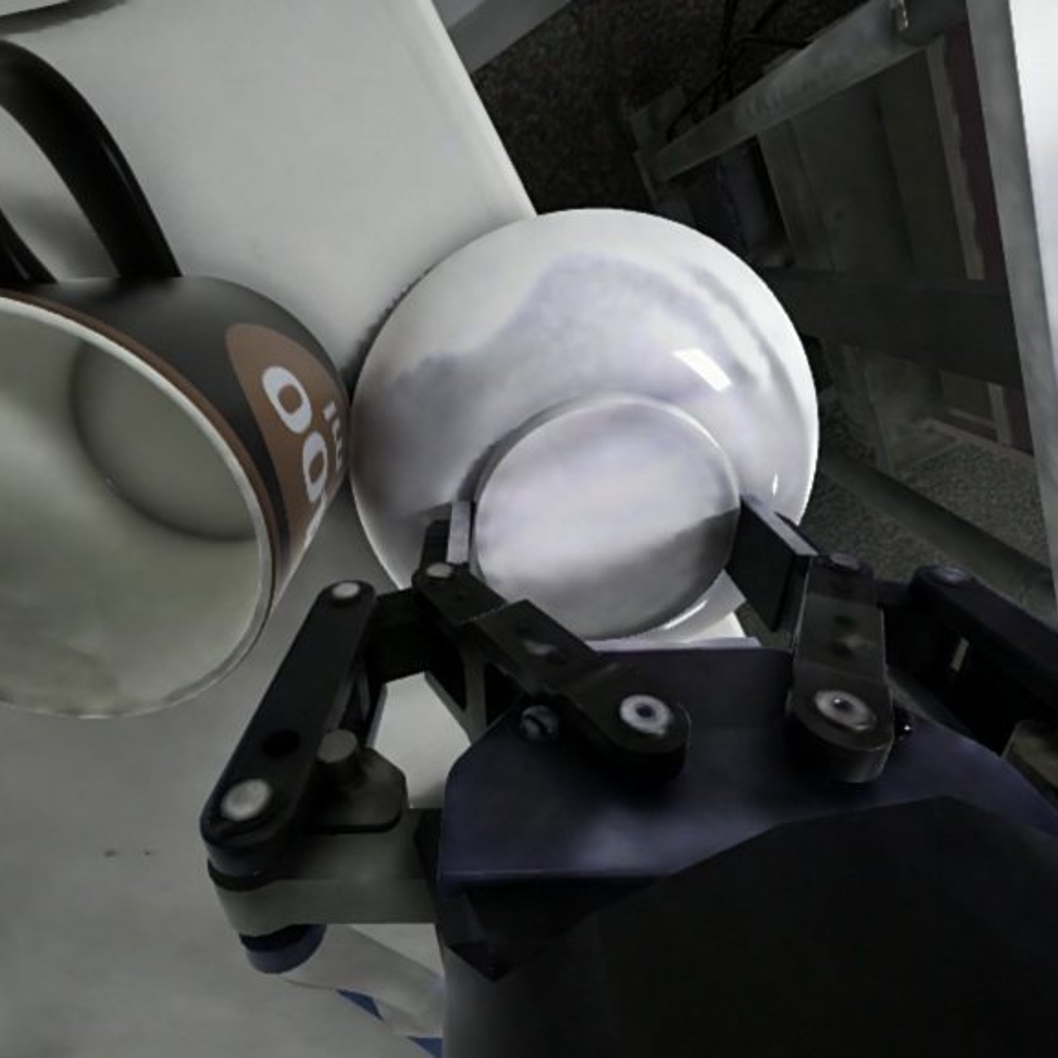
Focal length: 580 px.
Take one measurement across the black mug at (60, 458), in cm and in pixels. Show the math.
Actual size ≈ 12.9 cm
Edges: (9, 705), (124, 154)
Size in pixels = √((124 - 9)² + (705 - 154)²) = 563 px
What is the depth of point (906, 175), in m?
0.660
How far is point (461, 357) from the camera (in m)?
0.150
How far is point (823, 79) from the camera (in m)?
0.417
